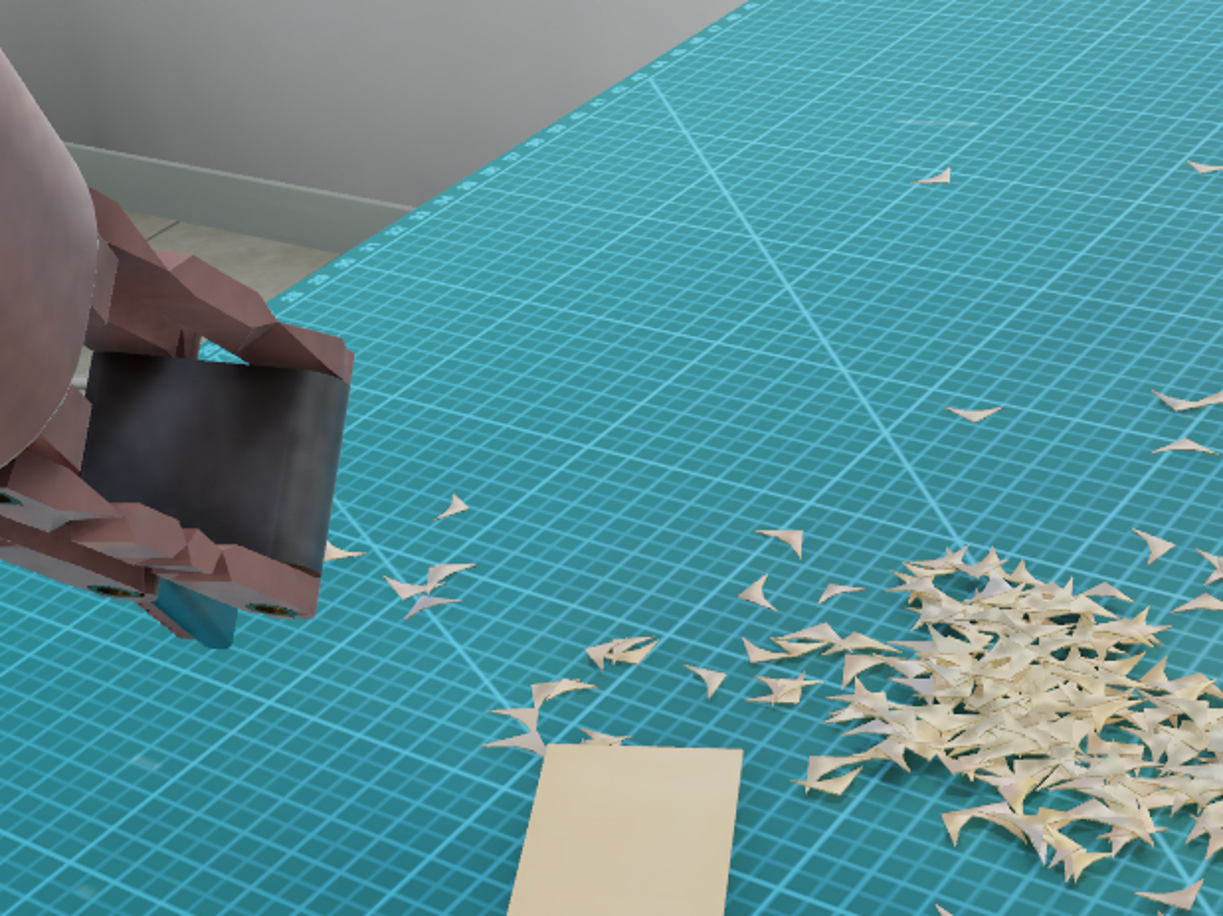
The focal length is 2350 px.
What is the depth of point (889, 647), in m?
0.402
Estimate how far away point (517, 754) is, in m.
0.392
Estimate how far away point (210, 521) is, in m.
0.260
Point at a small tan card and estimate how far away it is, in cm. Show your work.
Location: (598, 853)
Endpoints: (522, 849), (728, 874)
Apparent size = √((728 - 522)² + (874 - 849)²) = 208 px
Real size ≈ 3.2 cm
Distance = focal length · real size / apparent size = 2350 · 3.2 / 208 = 36.2 cm
